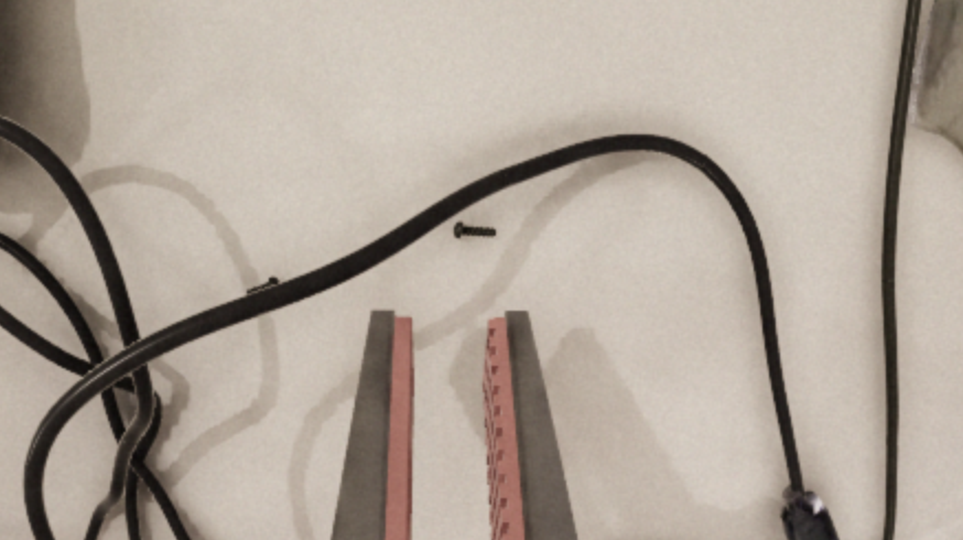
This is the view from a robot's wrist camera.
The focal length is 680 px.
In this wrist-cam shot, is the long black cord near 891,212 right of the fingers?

Yes.

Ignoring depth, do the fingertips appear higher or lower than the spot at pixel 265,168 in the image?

In the image, the fingertips appear lower than the spot at pixel 265,168.

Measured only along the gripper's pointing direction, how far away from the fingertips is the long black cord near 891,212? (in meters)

Measured along the approach axis, the fingertips are short of the long black cord near 891,212 by 0.035m.

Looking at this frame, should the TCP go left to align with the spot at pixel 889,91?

No.

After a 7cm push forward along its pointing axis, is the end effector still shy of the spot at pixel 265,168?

No.

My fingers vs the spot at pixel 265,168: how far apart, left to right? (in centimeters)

The arm's lateral step to align the jaws with the spot at pixel 265,168 is 4.0cm to the left.

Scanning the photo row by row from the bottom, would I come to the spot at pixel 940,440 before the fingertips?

Yes.

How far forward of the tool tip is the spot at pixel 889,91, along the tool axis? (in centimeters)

The approach-axis offset between the TCP and the spot at pixel 889,91 is 5.2cm.

